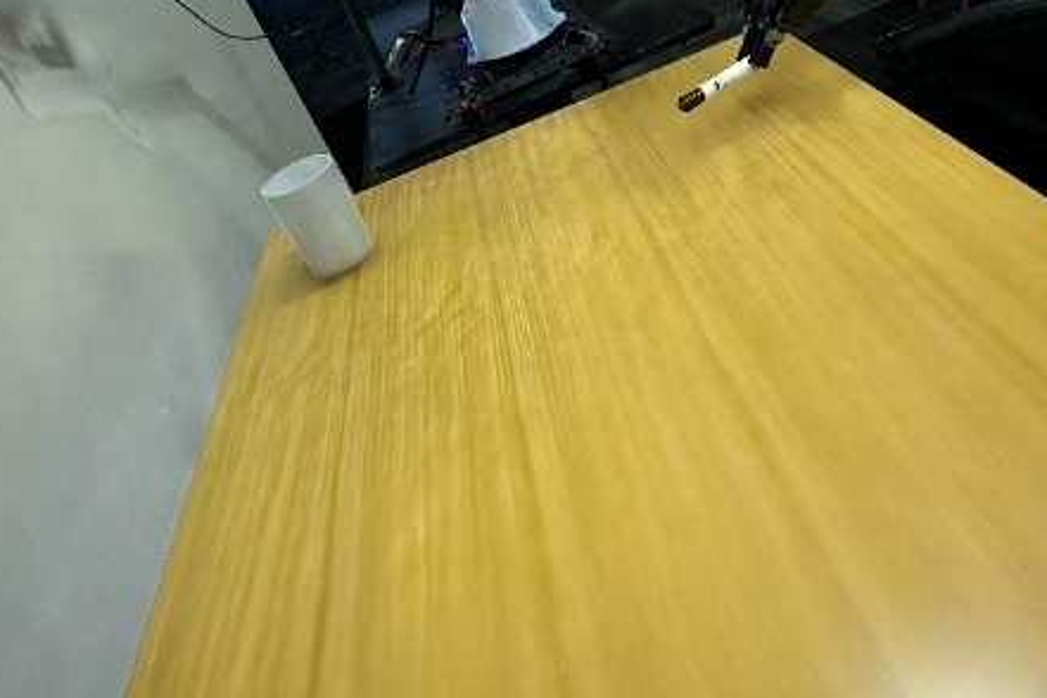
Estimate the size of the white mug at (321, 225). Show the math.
Actual size ~ 14.7 cm
Endpoints: (291, 164), (345, 272)
Apparent size = sqrt((345 - 291)**2 + (272 - 164)**2) = 121 px
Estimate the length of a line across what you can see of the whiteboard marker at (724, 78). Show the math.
Actual size ~ 5.9 cm
Endpoints: (703, 92), (750, 64)
Apparent size = sqrt((750 - 703)**2 + (92 - 64)**2) = 55 px
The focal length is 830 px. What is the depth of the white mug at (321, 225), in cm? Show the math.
Depth = focal length * actual size / apparent size = 830 * 14.7 / 121 = 100.8 cm
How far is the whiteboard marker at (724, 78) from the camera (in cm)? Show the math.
Depth = focal length * actual size / apparent size = 830 * 5.9 / 55 = 89.0 cm
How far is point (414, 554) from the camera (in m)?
0.593
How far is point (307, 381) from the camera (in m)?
0.836
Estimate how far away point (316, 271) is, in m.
1.001
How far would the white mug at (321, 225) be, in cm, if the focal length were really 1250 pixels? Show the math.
Depth = focal length * actual size / apparent size = 1250 * 14.7 / 121 = 151.9 cm
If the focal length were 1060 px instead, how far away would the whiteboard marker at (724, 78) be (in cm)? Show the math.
Depth = focal length * actual size / apparent size = 1060 * 5.9 / 55 = 113.7 cm
